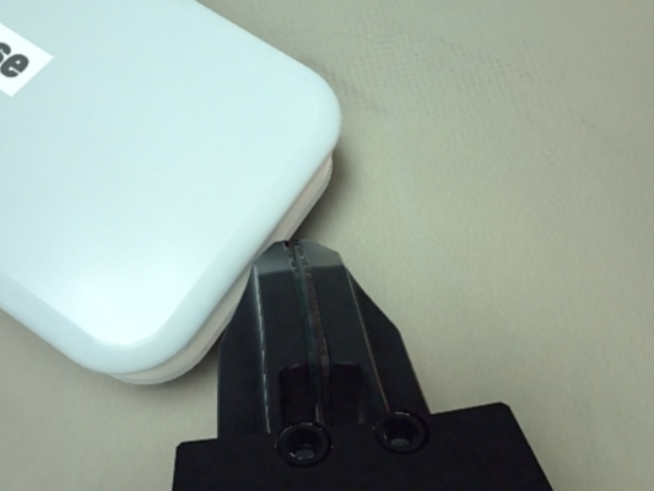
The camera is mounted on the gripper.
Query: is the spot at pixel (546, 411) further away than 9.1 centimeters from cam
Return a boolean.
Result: true
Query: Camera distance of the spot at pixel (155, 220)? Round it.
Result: 11 centimeters
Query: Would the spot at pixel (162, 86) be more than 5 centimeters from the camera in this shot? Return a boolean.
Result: true
